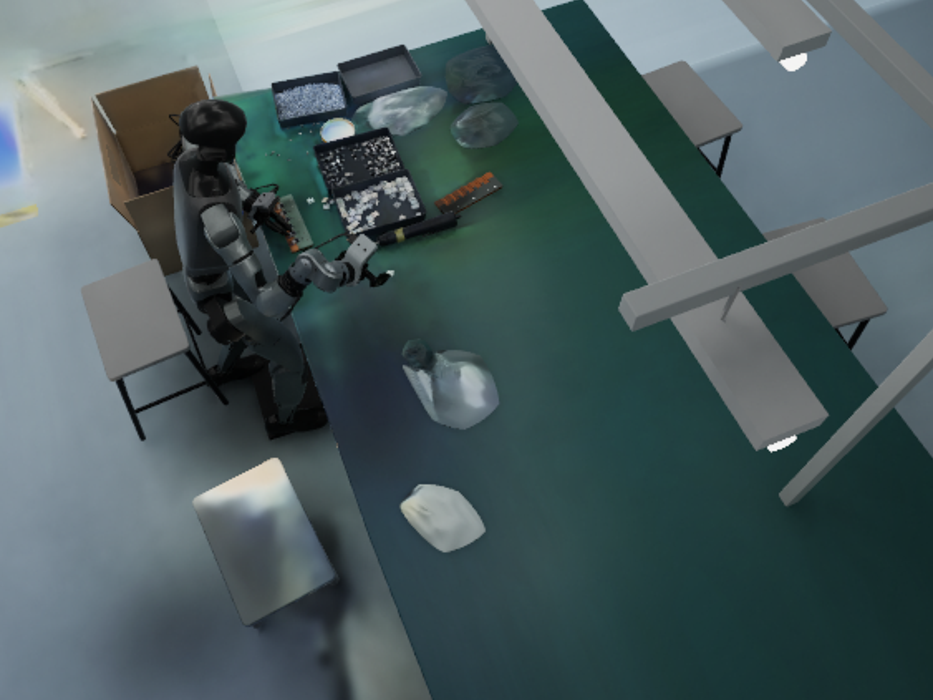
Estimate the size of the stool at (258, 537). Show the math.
True size ≈ 35.5 cm
Edge pixels: (229, 479), (292, 603)
Size in pixels = √((292 - 229)² + (603 - 479)²) = 139 px
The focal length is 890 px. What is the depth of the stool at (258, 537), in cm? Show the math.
Depth = focal length × true size / size in pixels = 890 × 35.5 / 139 = 227.3 cm
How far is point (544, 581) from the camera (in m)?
1.84
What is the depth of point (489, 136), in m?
2.50
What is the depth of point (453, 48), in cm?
272.0
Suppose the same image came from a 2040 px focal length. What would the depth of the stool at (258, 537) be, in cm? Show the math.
Depth = focal length × true size / size in pixels = 2040 × 35.5 / 139 = 521.0 cm
